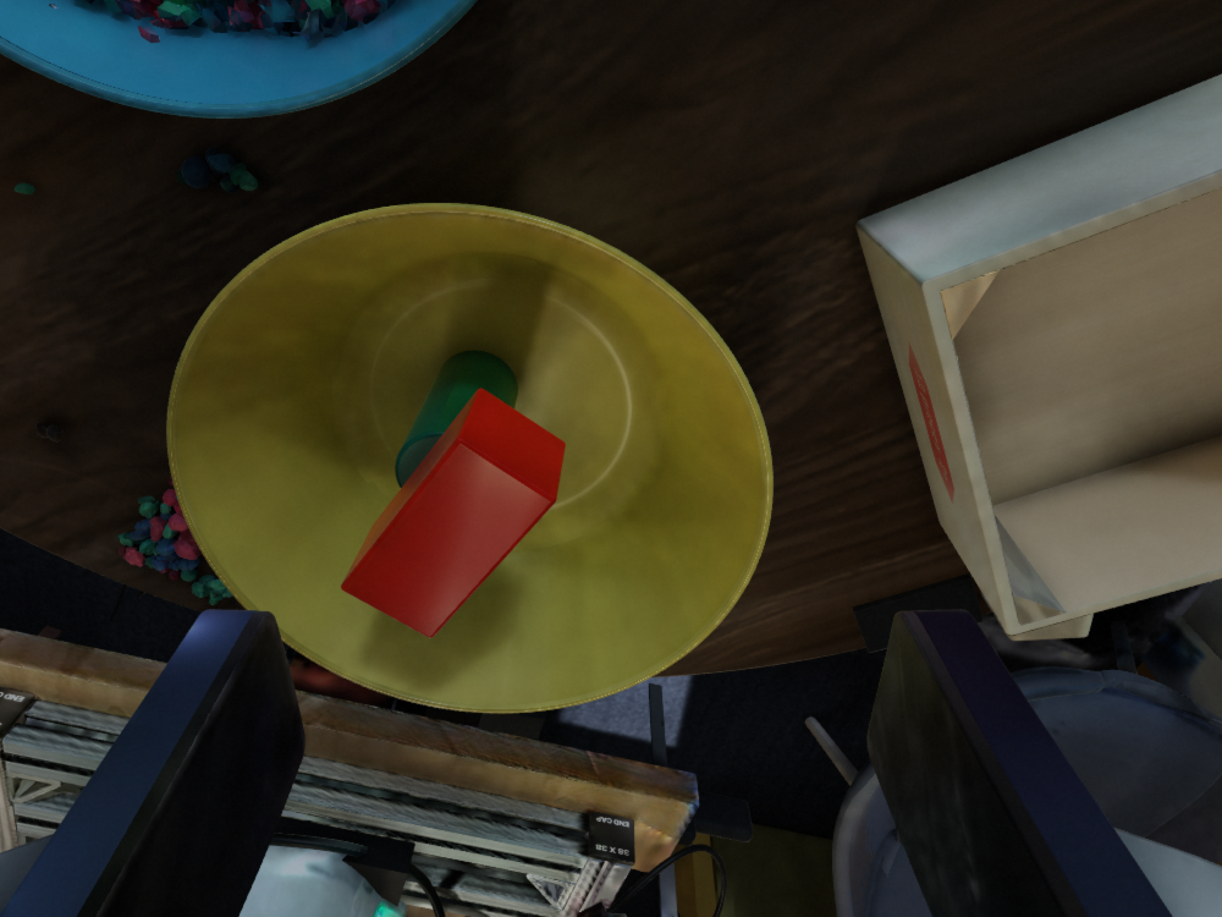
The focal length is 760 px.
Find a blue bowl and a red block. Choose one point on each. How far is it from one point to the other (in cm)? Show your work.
Blue bowl: at (21, 34), depth ~ 16.9 cm
Red block: at (450, 536), depth ~ 19.2 cm
Offset across the image ~ 14.7 cm
Depth offset = 19.2 - 16.9 = 2.3 cm
Straight-line distance = sqrt(offset across the image**2 + depth offset**2) = sqrt(14.7**2 + 2.3**2) = 14.9 cm
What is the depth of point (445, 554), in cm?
19.5
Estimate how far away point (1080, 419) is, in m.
0.273
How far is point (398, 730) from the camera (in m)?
0.598
